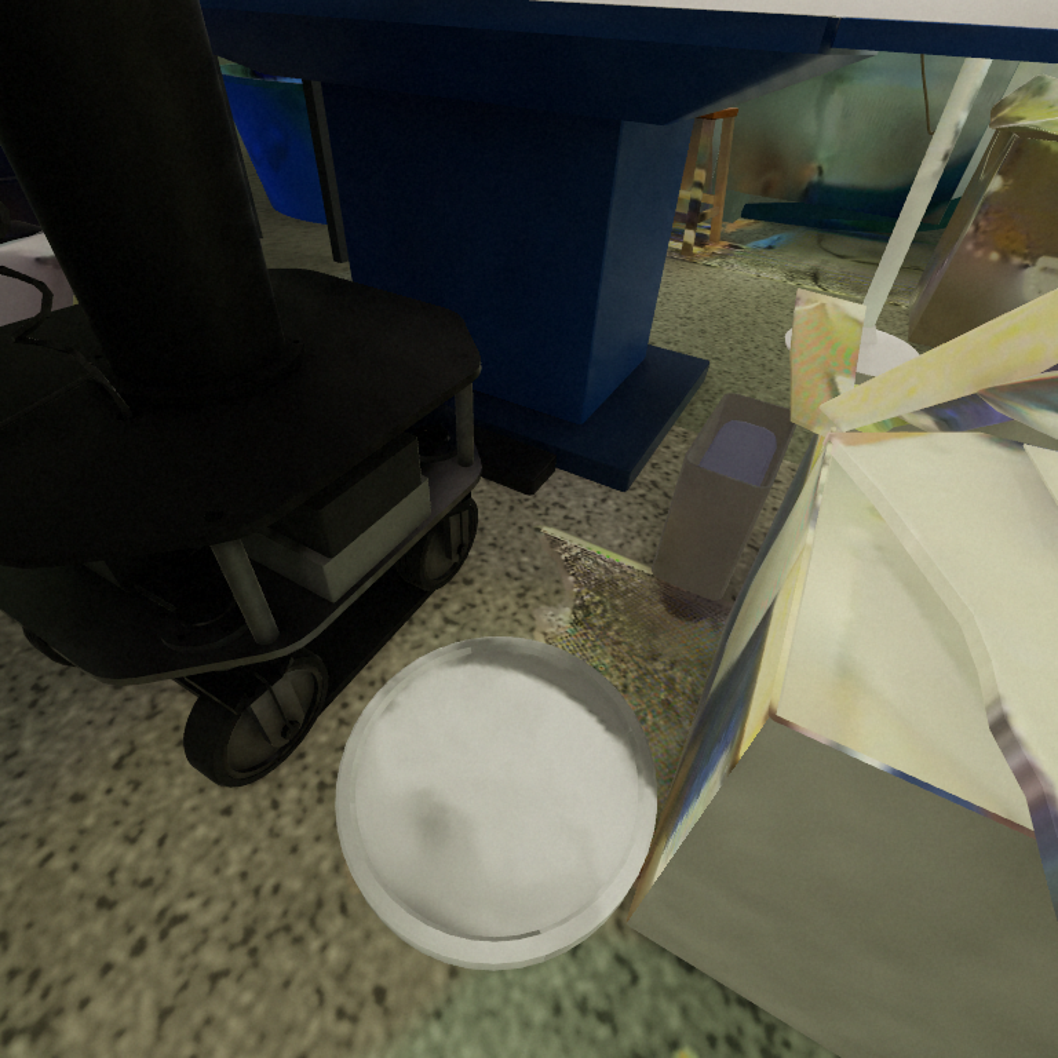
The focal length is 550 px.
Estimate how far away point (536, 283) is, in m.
1.021
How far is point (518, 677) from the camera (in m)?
0.560
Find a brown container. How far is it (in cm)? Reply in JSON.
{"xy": [725, 503], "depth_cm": 76.3}
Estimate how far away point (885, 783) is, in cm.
26.2
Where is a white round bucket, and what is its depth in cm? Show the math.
Location: (520, 766)
Edge pixels: (379, 918), (612, 685)
Apparent size = sqrt((612 - 379)**2 + (918 - 685)**2) = 330 px
True size ~ 27.4 cm
Distance from the camera = focal length * true size / apparent size = 550 * 27.4 / 330 = 45.7 cm
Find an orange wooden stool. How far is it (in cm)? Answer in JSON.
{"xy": [697, 188], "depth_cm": 213.1}
